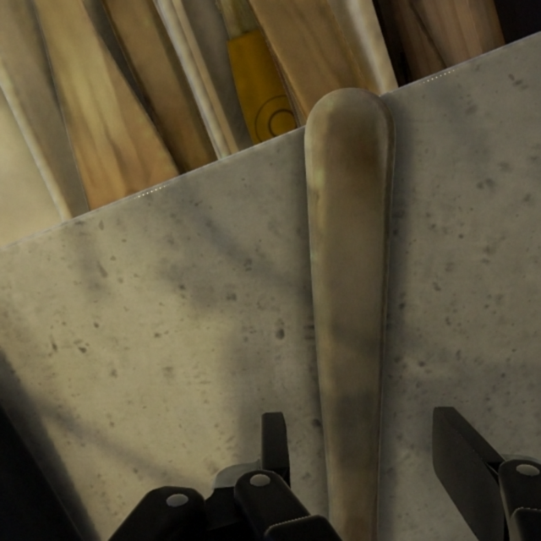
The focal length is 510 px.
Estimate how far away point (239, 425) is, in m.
0.184
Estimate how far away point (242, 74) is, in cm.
29.8
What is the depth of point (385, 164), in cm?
15.6
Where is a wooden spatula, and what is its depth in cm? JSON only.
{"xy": [357, 236], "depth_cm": 15.9}
